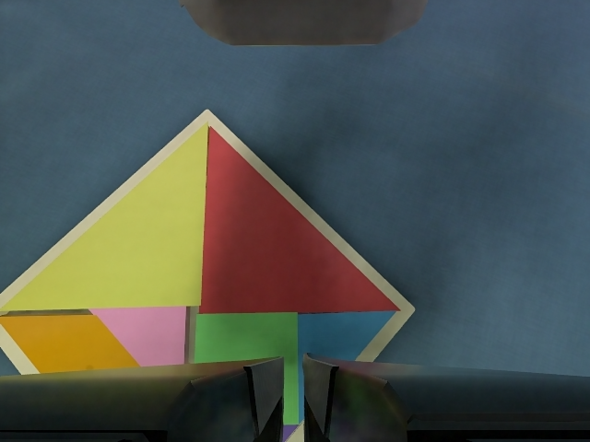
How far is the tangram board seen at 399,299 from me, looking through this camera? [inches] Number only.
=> 3.7
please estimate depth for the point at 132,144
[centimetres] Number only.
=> 11.2
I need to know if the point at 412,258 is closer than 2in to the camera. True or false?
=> false
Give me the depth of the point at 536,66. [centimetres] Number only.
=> 12.0
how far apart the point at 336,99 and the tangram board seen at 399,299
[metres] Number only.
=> 0.103
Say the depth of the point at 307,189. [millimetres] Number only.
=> 109
